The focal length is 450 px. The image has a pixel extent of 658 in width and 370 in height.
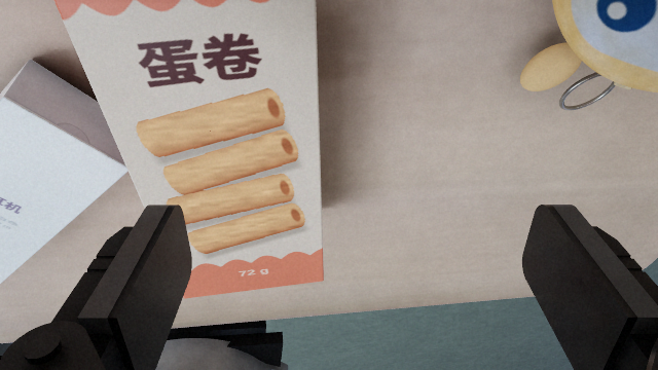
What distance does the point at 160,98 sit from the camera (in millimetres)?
173

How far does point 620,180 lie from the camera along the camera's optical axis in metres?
0.34

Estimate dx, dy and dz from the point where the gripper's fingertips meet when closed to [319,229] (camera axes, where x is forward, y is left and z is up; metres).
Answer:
(0.120, 0.012, -0.014)

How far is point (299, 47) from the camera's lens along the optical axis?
6.59 inches

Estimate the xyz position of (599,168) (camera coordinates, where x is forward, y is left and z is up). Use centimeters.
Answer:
(32.4, -19.3, 1.2)

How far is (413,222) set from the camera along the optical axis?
1.104 ft

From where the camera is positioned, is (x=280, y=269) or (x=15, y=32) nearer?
(x=15, y=32)

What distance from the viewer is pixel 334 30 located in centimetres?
22.6

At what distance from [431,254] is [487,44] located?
0.592 ft

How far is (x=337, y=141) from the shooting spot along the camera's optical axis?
0.27 m

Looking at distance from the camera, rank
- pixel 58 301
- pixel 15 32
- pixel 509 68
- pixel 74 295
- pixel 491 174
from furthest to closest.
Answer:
1. pixel 58 301
2. pixel 491 174
3. pixel 509 68
4. pixel 15 32
5. pixel 74 295

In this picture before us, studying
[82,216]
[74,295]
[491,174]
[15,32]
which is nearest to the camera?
[74,295]

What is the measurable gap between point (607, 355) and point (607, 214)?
0.33 m

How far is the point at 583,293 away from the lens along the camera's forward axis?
89 millimetres

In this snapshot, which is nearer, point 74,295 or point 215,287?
point 74,295

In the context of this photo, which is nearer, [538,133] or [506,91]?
[506,91]

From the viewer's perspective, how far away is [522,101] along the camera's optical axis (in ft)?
0.90

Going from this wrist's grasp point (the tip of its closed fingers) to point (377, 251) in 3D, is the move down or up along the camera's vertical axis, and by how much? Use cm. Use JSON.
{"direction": "down", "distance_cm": 4.2}

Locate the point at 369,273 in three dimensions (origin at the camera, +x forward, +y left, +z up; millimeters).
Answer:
(374, -33, -73)

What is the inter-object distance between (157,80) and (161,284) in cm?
9.8

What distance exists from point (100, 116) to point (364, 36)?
13.9 cm

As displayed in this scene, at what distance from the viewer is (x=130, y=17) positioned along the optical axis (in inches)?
5.97

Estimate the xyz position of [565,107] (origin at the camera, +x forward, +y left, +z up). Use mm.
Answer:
(240, -125, 41)

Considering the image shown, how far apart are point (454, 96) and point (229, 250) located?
0.15 m

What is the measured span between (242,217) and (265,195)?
0.02 meters

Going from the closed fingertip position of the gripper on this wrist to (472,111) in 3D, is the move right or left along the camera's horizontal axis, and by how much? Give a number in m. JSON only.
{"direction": "right", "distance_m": 0.079}

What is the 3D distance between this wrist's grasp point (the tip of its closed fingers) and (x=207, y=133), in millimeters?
95
